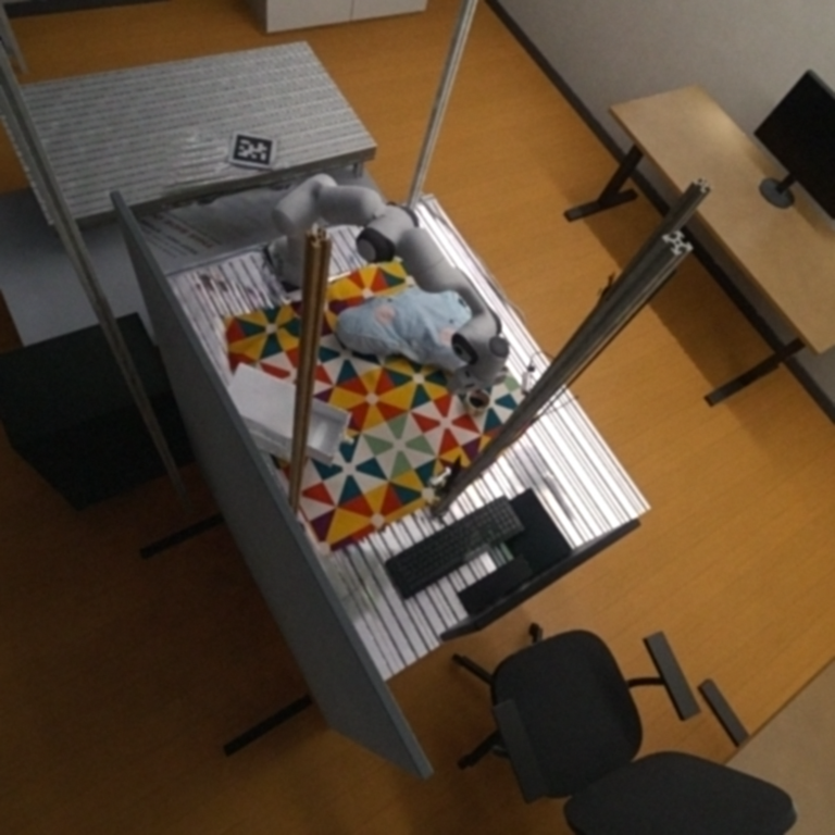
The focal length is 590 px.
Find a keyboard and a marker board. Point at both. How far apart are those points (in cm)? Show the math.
Keyboard: pixel (463, 547), depth ≈ 186.9 cm
Marker board: pixel (245, 147), depth ≈ 249.8 cm
Difference across the image ≈ 177.4 cm
Depth difference = 249.8 - 186.9 = 62.9 cm
Distance = √(difference across the image² + depth difference²) = √(177.4² + 62.9²) = 188.2 cm
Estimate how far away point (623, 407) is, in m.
3.194
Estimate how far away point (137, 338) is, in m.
2.004
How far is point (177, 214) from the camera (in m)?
2.561
